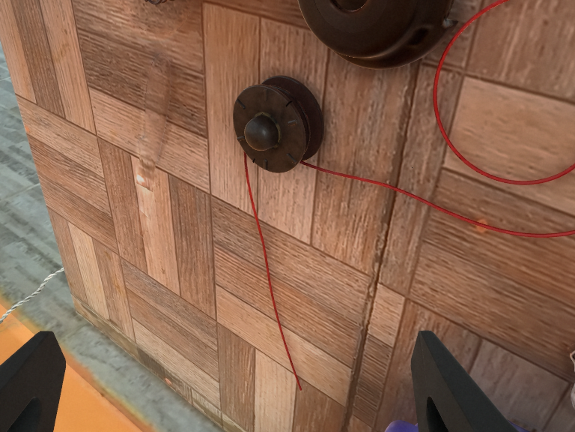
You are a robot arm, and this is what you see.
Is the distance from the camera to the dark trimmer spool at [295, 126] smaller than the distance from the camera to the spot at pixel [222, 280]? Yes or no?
Yes

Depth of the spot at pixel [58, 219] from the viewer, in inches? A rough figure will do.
Around 25 inches

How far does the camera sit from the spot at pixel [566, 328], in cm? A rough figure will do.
Around 28 centimeters

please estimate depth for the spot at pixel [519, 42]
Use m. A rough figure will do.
Around 0.23 meters

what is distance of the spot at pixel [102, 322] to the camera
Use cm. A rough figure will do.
Around 71 centimeters

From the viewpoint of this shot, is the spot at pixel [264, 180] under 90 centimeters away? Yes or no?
Yes

